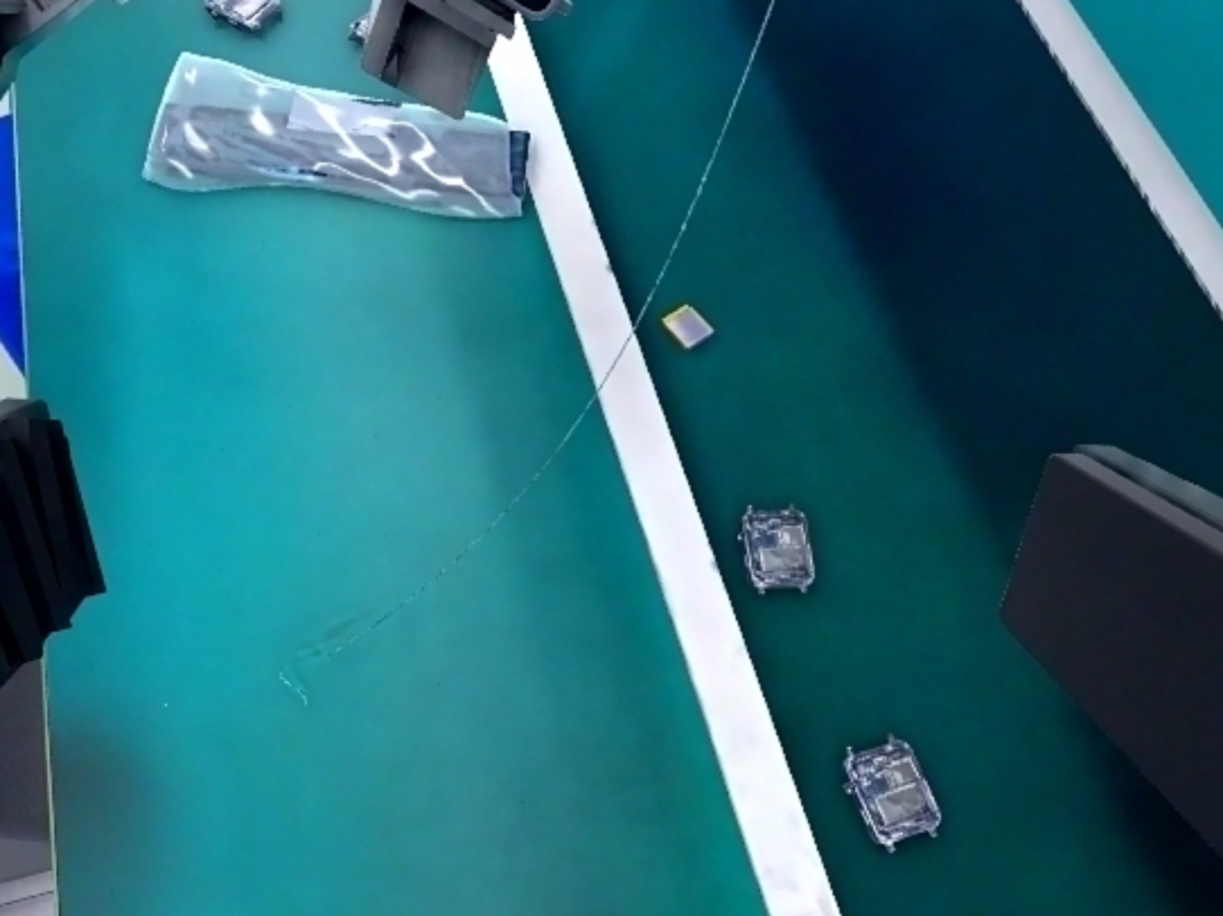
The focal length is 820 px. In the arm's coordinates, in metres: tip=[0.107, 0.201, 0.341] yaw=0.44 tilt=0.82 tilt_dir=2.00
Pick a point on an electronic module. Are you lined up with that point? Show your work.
Electronic module: pixel (876, 786)
Spot straight below the gripper: (538, 811)
Error right in the picture: about 0.183 m
Error up in the picture: about 0.020 m
Picture right, in the arm's axes = (cos(yaw), sin(yaw)) = (cos(0.44), sin(0.44)) = (0.905, 0.426)
Picture up, in the arm's axes = (-sin(yaw), cos(yaw)) = (-0.426, 0.905)
Move = error right * picture right + error up * picture up = 0.183 * (0.905, 0.426) + 0.020 * (-0.426, 0.905) = (0.157, 0.096) m
Goal = tip + move = (0.107, 0.201) + (0.157, 0.096) = (0.264, 0.297) m
Length of the move = sqrt(0.157^2 + 0.096^2) = 0.184 m
Lined up (within 0.02 m)? 0.184 >= 0.02, so no
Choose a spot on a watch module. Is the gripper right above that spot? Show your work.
Watch module: pixel (768, 535)
Spot straight below the gripper: (538, 811)
Error right in the picture: about 0.132 m
Error up in the picture: about 0.166 m
Picture right, in the arm's axes = (cos(yaw), sin(yaw)) = (cos(0.44), sin(0.44)) = (0.905, 0.426)
Picture up, in the arm's axes = (-sin(yaw), cos(yaw)) = (-0.426, 0.905)
Move = error right * picture right + error up * picture up = 0.132 * (0.905, 0.426) + 0.166 * (-0.426, 0.905) = (0.049, 0.206) m
Goal = tip + move = (0.107, 0.201) + (0.049, 0.206) = (0.156, 0.407) m
Length of the move = sqrt(0.049^2 + 0.206^2) = 0.212 m
Lined up (within 0.02 m)? 0.212 >= 0.02, so no
